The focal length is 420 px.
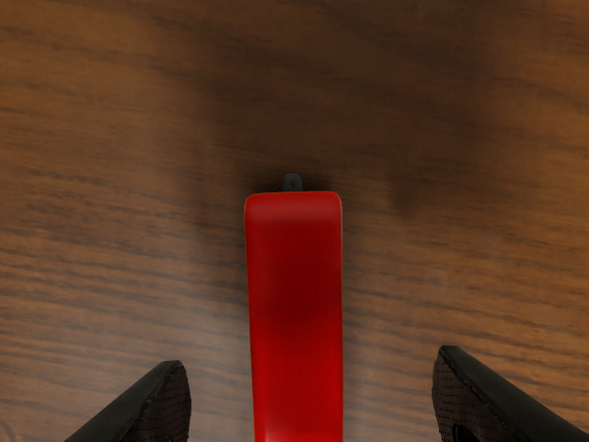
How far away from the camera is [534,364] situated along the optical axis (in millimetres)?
133

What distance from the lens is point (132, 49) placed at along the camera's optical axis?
12.1cm

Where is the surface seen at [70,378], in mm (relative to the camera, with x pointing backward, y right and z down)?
(-134, -71, 50)

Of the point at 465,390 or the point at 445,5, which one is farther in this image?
the point at 445,5

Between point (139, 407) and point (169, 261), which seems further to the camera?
point (169, 261)

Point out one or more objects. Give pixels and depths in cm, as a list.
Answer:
- red stapler (287,386): 9.7 cm

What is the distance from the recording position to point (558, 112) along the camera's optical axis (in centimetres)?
12.3

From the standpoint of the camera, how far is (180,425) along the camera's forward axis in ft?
0.284

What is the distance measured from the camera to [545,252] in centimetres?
12.8

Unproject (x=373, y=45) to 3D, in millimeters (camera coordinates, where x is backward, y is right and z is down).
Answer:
(-121, 23, -50)

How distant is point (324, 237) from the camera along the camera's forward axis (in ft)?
0.320

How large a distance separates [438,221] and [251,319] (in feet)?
0.213

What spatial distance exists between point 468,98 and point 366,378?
3.58 inches

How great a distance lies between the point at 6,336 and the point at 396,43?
0.148m

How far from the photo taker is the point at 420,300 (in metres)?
0.130

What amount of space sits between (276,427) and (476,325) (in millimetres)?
71

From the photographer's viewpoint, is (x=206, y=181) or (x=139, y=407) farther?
(x=206, y=181)

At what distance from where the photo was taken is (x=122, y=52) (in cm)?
12.1
